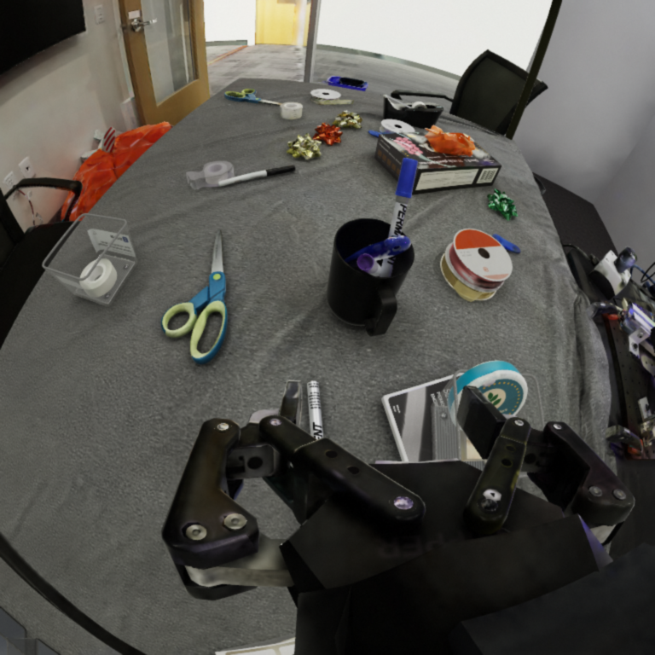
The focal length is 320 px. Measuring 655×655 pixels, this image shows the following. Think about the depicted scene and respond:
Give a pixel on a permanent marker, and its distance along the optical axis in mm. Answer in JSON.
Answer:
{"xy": [397, 213], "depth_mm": 306}

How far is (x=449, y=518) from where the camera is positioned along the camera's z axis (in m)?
0.070

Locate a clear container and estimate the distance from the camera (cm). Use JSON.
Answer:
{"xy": [83, 235], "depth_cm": 35.0}

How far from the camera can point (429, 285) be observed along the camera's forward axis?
16.91 inches

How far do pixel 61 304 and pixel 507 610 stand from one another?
1.730 feet

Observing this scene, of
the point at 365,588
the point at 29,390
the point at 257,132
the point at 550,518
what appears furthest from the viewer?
the point at 257,132

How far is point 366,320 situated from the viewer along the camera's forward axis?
1.165 feet

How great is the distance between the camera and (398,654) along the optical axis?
0.026 m

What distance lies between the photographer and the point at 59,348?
1.052ft

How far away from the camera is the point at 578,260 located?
0.519 meters

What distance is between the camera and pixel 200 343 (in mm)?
352

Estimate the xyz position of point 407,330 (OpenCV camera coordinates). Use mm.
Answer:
(99, 4, 390)

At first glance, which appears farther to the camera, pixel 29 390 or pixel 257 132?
pixel 257 132

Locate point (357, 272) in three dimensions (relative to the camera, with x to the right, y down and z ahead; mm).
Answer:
(28, -50, 290)

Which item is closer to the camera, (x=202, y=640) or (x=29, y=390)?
(x=202, y=640)

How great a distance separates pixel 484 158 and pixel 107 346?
738mm

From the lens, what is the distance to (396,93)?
3.862 ft

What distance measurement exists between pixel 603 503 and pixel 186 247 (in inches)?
19.16

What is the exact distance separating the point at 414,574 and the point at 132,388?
364 mm
